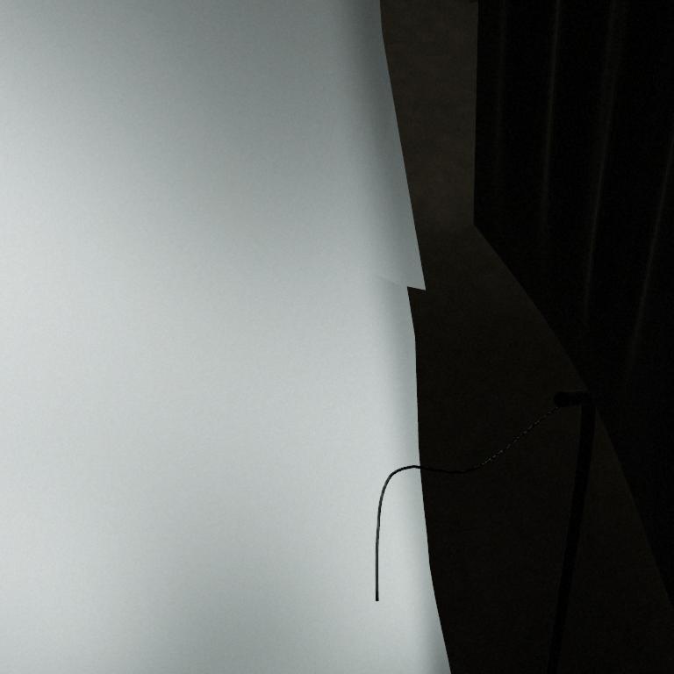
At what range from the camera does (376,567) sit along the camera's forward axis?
55.9cm

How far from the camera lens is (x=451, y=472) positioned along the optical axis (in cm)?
68.6
